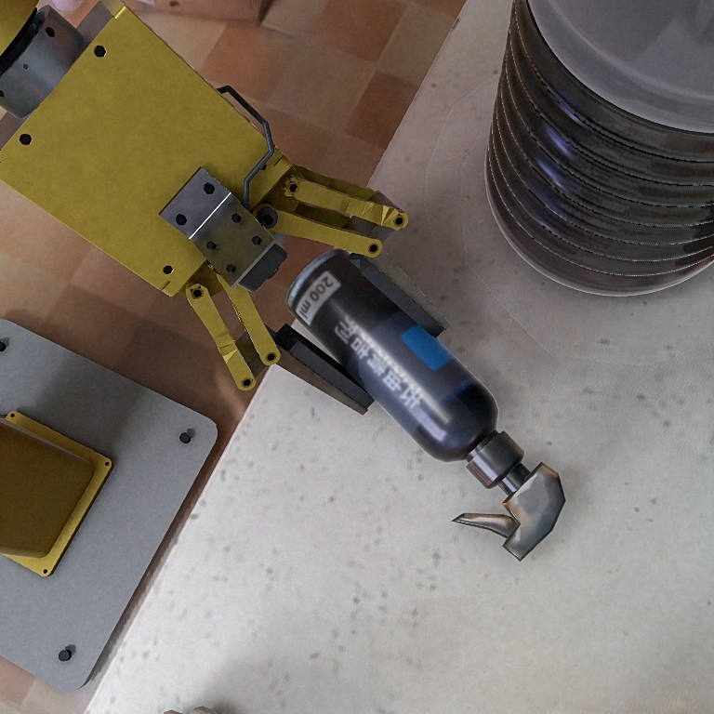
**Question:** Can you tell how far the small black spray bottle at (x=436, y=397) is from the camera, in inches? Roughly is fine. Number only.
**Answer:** 17

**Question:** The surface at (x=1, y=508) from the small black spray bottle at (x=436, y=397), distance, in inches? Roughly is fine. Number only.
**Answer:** 31

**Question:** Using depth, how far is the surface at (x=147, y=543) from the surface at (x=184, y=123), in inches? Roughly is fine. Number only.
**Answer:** 39

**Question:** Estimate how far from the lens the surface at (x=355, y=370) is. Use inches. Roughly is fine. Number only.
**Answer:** 18

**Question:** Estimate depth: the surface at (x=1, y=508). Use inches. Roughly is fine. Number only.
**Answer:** 40

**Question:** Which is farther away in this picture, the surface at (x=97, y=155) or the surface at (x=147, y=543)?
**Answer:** surface at (x=147, y=543)

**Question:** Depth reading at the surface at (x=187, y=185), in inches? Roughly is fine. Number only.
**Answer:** 13

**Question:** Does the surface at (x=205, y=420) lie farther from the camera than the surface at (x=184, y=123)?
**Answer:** Yes.

